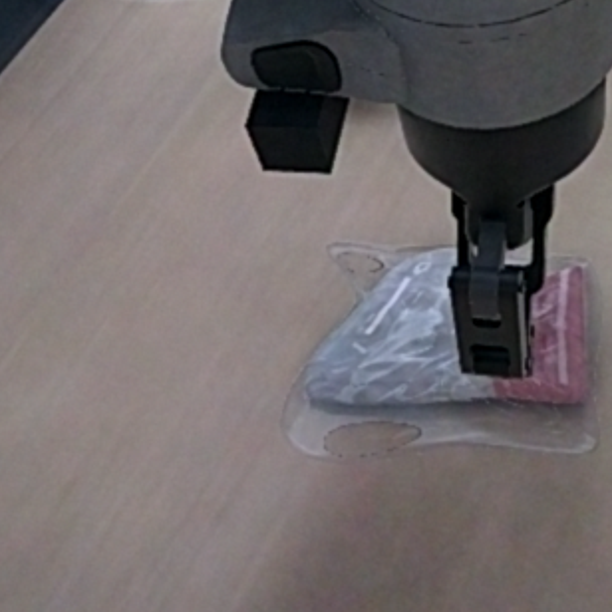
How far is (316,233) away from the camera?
60.5 centimetres

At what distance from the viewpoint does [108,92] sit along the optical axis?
69.7 centimetres

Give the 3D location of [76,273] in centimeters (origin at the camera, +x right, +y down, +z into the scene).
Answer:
(-13.3, -2.0, 62.8)

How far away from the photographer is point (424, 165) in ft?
1.240

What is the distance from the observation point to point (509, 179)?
36.0 centimetres

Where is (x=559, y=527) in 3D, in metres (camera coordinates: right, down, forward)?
(0.117, 0.101, 0.494)

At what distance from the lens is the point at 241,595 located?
51.3 centimetres

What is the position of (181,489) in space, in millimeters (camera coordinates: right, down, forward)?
(-61, 90, 546)

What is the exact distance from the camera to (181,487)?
1.793ft

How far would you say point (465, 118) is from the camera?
0.326m

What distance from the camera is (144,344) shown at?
594 mm

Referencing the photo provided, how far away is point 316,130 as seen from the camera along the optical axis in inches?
13.61
